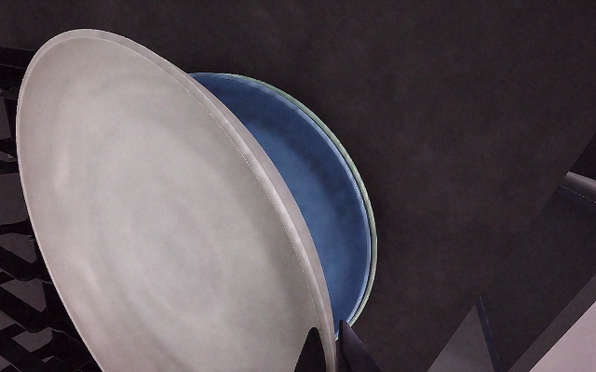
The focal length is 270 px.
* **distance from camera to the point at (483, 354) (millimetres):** 920
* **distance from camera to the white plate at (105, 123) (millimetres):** 138
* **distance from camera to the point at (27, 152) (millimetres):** 146
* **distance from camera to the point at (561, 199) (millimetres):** 452
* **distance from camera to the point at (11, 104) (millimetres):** 259
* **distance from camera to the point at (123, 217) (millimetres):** 153
